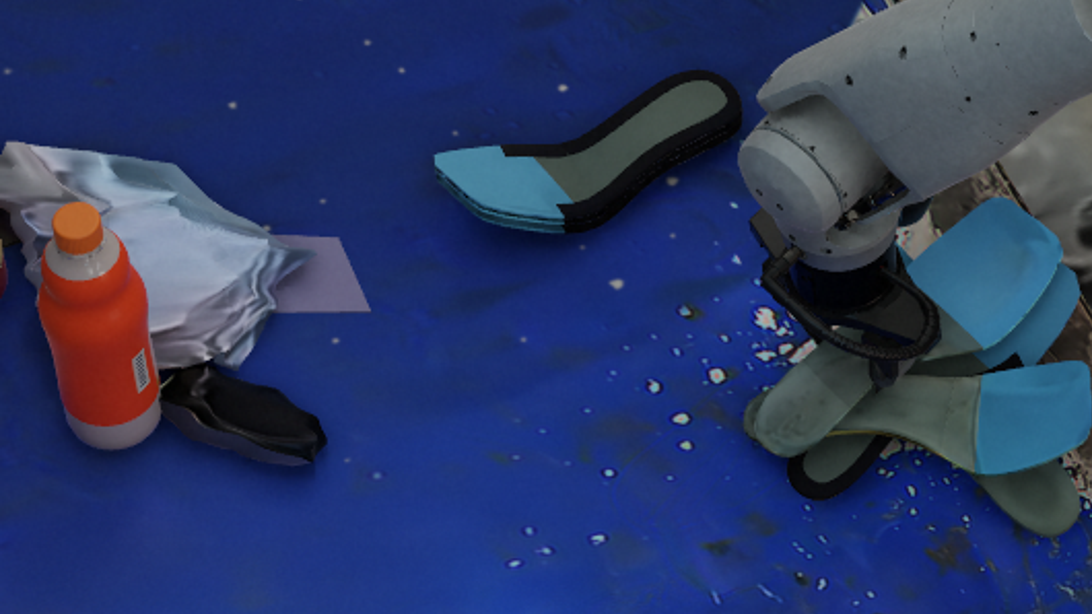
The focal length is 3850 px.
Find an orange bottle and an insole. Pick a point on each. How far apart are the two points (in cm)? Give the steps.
Orange bottle: at (99, 390), depth ≈ 249.1 cm
Insole: at (540, 176), depth ≈ 267.1 cm
Gap across the image ≈ 30.7 cm
Depth gap = 267.1 − 249.1 = 18.0 cm
Straight-line distance = √(gap across the image² + depth gap²) = √(30.7² + 18.0²) = 35.6 cm
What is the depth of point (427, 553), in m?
2.50
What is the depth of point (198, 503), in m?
2.52
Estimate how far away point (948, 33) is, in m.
2.20
